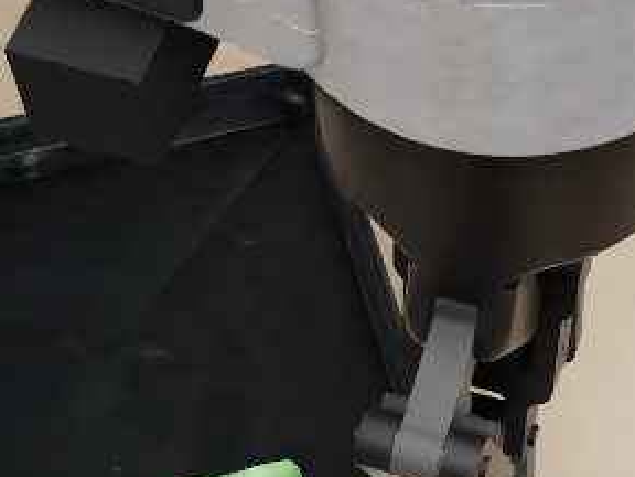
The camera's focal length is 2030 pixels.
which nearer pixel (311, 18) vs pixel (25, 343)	pixel (311, 18)
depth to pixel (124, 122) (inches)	14.1
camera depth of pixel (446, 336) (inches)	15.4
